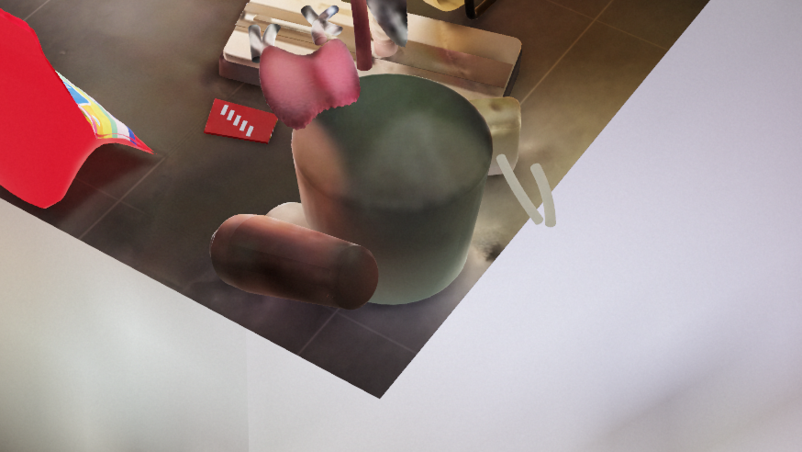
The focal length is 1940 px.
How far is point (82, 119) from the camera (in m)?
2.13
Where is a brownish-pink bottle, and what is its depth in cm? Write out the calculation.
Pixel: (236, 244)
Opposite edges: (285, 298), (302, 227)
Size in the image = sqrt((302 - 285)^2 + (298 - 227)^2) = 73 px
True size: about 7.9 cm
Distance from the camera = focal length * true size / size in the image = 1940 * 7.9 / 73 = 209.9 cm
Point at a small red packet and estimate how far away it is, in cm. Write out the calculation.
Pixel: (233, 118)
Opposite edges: (209, 115), (272, 132)
Size in the image = sqrt((272 - 209)^2 + (132 - 115)^2) = 65 px
True size: about 8.3 cm
Distance from the camera = focal length * true size / size in the image = 1940 * 8.3 / 65 = 247.7 cm
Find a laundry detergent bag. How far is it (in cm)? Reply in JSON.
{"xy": [5, 118], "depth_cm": 219.7}
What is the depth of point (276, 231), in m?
2.10
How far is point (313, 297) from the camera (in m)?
2.05
